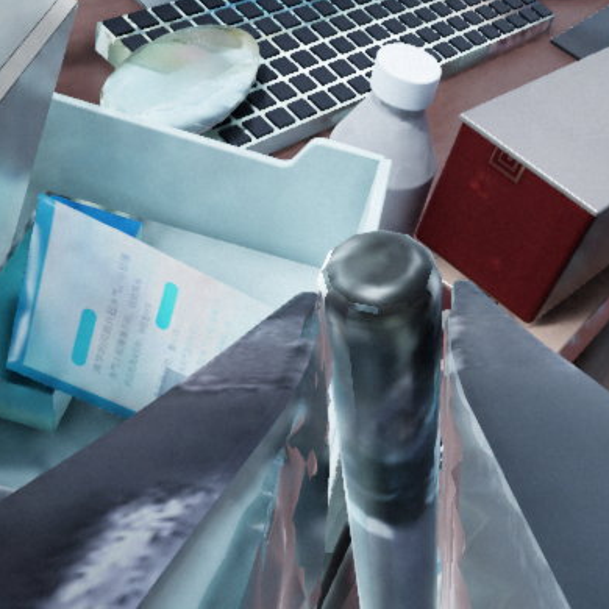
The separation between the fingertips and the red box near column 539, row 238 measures 34.6cm.
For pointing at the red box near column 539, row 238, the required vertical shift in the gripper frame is down.
